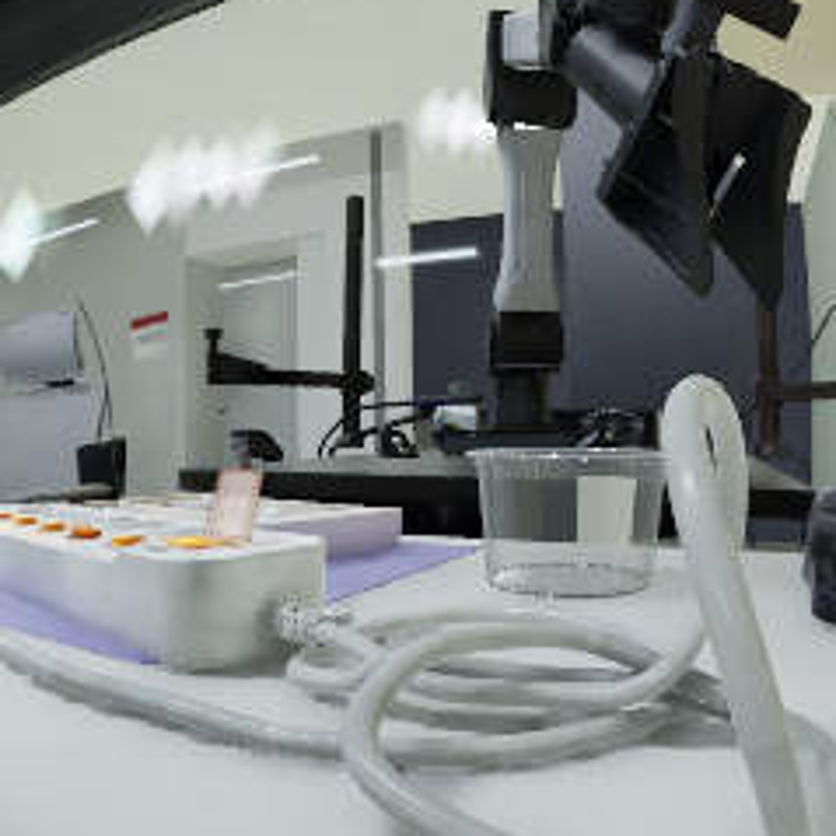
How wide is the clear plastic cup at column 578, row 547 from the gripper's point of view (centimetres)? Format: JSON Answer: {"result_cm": 9.2}
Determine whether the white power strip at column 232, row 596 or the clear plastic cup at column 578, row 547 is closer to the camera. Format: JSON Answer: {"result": "white power strip"}
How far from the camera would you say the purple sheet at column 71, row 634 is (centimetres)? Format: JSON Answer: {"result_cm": 30.0}
